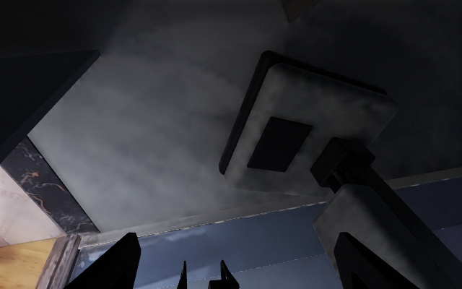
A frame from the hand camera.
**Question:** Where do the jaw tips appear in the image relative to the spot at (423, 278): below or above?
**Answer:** above

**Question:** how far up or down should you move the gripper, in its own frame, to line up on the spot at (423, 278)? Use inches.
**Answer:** 11.1 in down

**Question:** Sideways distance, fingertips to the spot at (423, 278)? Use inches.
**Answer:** 12.2 in right

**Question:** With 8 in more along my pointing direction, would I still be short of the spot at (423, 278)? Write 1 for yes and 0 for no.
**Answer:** 0

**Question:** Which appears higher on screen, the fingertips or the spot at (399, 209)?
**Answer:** the spot at (399, 209)

